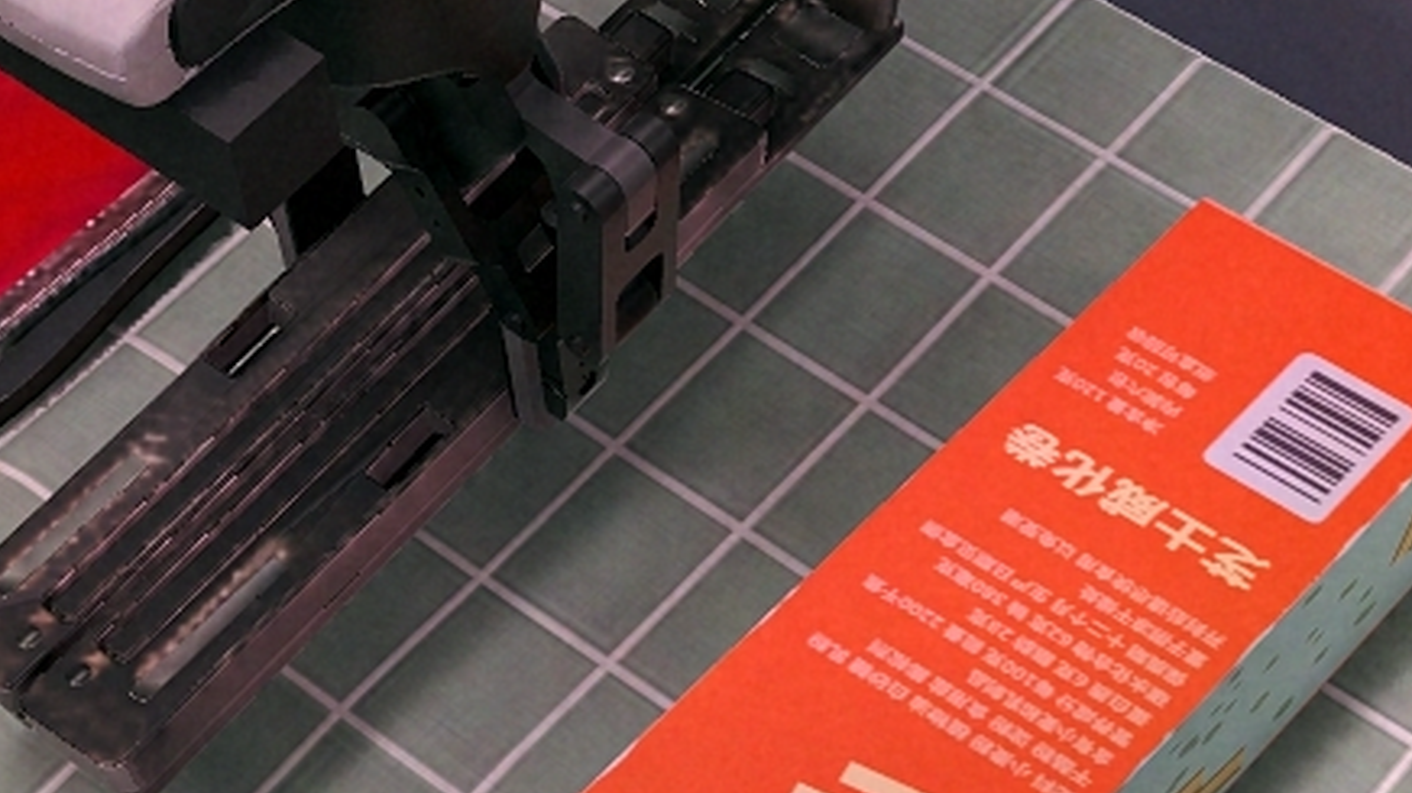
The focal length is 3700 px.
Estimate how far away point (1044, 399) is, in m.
0.809
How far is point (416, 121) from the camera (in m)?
0.745
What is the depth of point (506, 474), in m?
0.865
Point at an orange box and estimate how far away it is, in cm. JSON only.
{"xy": [1099, 490], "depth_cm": 79.4}
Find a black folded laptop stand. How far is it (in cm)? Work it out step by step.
Pixel: (208, 506)
Endpoints: (152, 399), (346, 601)
Apparent span = sqrt((346 - 152)^2 + (601 - 399)^2) = 280 px
Real span ≈ 6.3 cm
Distance = focal length * real span / apparent span = 3700 * 6.3 / 280 = 83.2 cm
